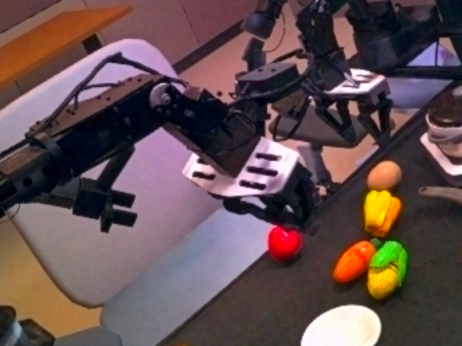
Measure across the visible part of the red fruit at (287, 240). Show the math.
Real size ≈ 4.0 cm
Endpoints: (275, 245), (300, 236)
Size in pixels = √((300 - 275)² + (245 - 236)²) = 27 px
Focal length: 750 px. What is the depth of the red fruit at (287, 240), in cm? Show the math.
Depth = focal length · real size / size in pixels = 750 · 4.0 / 27 = 111.1 cm
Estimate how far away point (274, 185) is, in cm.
64.8
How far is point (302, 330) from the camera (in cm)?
94.6
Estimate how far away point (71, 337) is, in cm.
146.3
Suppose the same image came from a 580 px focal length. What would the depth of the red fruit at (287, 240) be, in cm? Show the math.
Depth = focal length · real size / size in pixels = 580 · 4.0 / 27 = 85.9 cm
